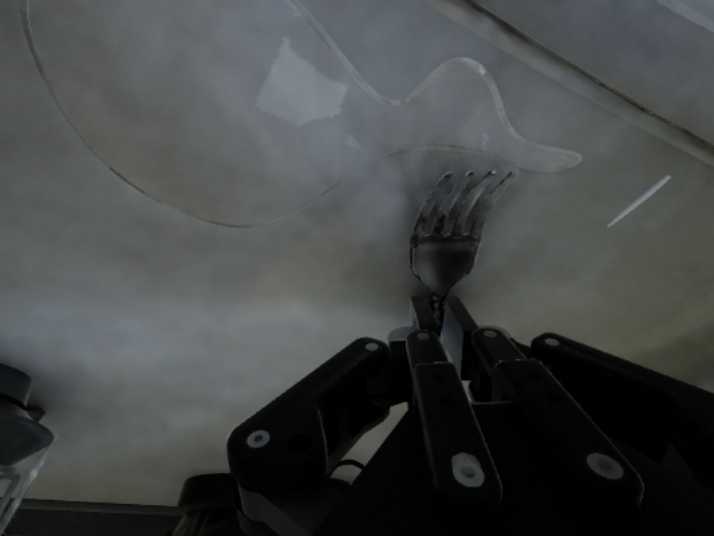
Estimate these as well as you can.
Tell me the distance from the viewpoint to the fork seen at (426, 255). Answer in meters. ~0.138 m
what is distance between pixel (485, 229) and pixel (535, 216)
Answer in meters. ~0.018 m
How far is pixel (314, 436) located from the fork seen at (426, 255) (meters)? ~0.082 m
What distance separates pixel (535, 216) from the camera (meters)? ~0.128 m
